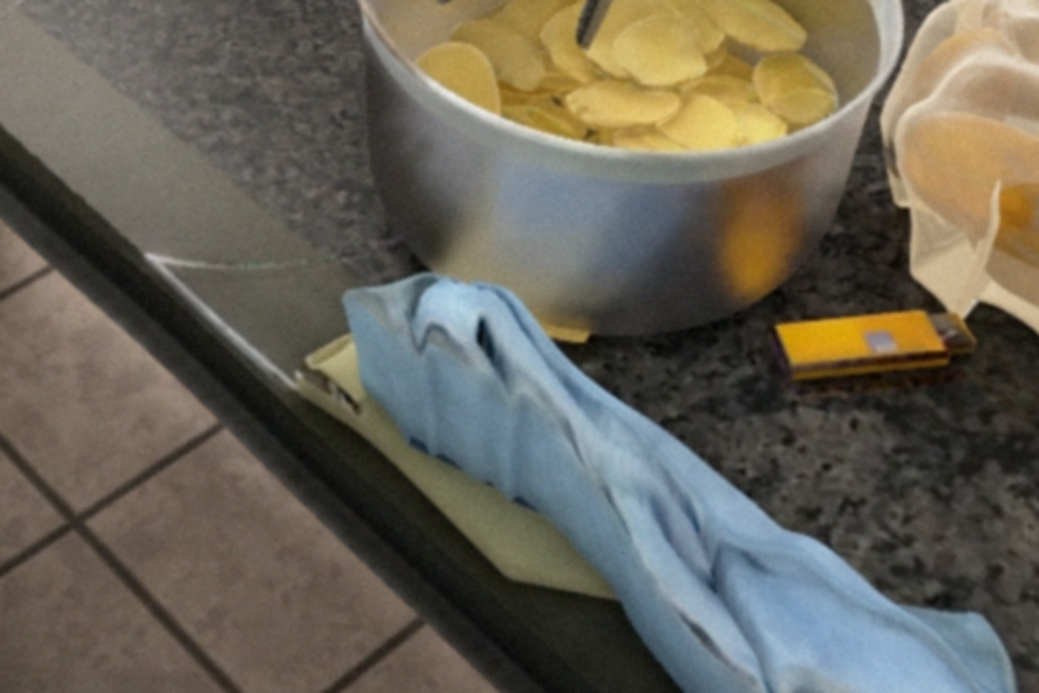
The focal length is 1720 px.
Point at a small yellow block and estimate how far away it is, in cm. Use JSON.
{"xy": [921, 332], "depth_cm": 79.8}
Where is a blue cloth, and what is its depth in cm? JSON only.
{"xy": [638, 514], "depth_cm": 66.3}
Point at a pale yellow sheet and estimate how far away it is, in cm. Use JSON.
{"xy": [554, 565], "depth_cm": 70.6}
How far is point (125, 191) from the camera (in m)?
0.886
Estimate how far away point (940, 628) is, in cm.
68.5
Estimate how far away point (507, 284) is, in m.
0.787
